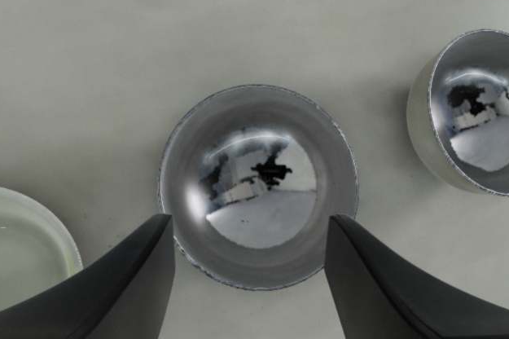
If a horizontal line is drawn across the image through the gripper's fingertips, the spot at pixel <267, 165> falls above it.
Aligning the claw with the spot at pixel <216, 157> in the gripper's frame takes 3 cm to the left and 4 cm down.
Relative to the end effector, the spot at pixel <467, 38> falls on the right.
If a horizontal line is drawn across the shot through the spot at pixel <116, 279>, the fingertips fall above it.
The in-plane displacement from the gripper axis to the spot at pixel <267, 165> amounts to 1 cm to the right and 5 cm down.
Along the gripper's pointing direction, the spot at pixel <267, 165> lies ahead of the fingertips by 18 cm.
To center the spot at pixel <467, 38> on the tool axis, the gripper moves 18 cm to the right and 4 cm up.
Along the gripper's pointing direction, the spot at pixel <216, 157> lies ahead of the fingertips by 18 cm.
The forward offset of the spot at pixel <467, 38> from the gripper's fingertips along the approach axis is 22 cm.
